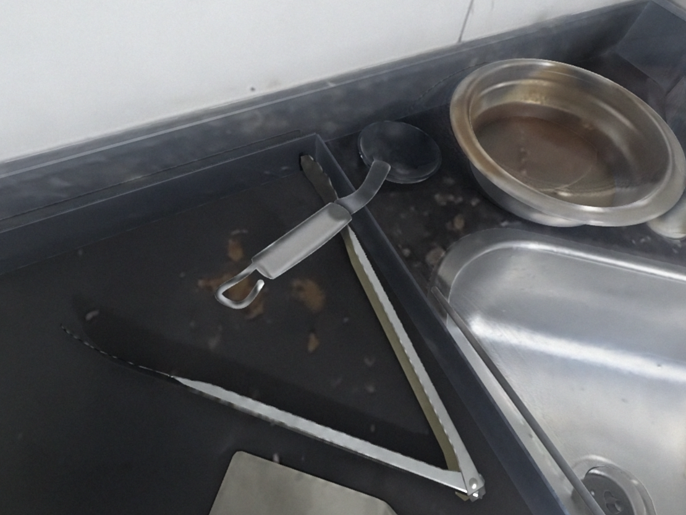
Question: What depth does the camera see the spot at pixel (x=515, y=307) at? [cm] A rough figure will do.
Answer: Approx. 48 centimeters.

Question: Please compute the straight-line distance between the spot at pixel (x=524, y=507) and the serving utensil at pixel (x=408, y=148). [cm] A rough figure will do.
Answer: Approx. 34 centimeters.

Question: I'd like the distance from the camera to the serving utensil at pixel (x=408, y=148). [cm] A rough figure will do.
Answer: Approx. 44 centimeters.

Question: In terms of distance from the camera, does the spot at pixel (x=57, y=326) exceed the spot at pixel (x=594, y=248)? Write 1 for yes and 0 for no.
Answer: 0

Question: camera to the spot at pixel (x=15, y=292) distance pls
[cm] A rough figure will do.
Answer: Approx. 31 centimeters.

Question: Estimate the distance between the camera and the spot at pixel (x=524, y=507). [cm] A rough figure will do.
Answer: Approx. 26 centimeters.

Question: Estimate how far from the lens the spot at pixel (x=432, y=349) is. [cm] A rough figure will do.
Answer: Approx. 31 centimeters.

